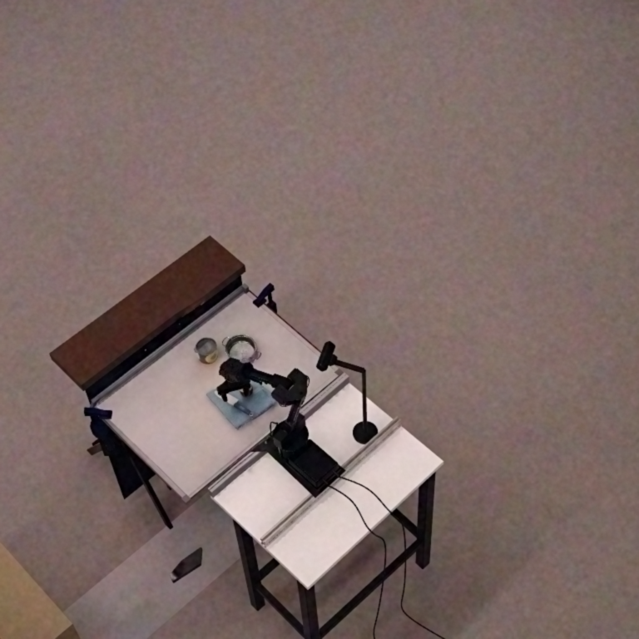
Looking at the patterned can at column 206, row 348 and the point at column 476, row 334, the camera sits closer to the patterned can at column 206, row 348.
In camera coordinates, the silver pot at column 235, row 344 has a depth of 409 centimeters.
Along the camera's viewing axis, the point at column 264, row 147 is 555 centimeters out.
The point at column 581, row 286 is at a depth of 507 centimeters.
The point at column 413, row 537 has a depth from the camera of 449 centimeters.
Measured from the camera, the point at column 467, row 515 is 453 centimeters away.
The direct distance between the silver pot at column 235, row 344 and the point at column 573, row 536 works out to 137 centimeters.
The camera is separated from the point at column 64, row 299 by 514 centimeters.
